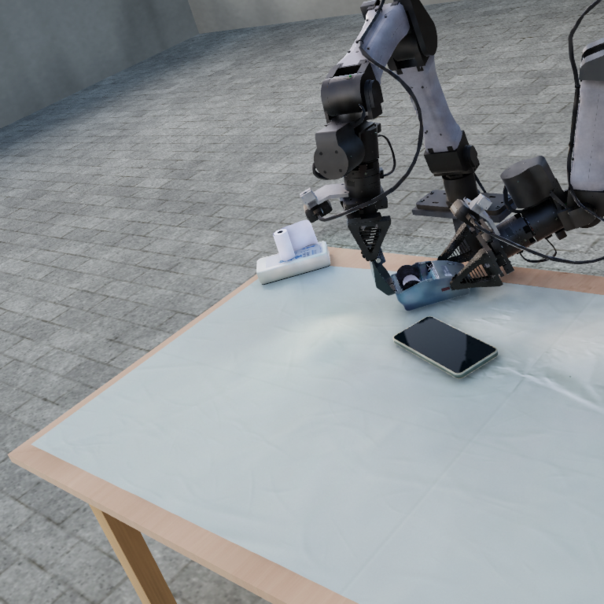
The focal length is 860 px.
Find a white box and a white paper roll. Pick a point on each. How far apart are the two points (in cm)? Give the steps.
White box: pixel (289, 268), depth ≈ 167.0 cm
White paper roll: pixel (294, 237), depth ≈ 169.9 cm
Gap in the image plane ≈ 6.3 cm
Depth gap = 169.9 - 167.0 = 2.9 cm
Distance = √(gap in the image plane² + depth gap²) = √(6.3² + 2.9²) = 6.9 cm
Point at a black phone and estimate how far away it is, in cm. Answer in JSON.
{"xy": [462, 355], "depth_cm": 125.4}
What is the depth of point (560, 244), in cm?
254.7
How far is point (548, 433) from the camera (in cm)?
107.3
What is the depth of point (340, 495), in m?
1.088
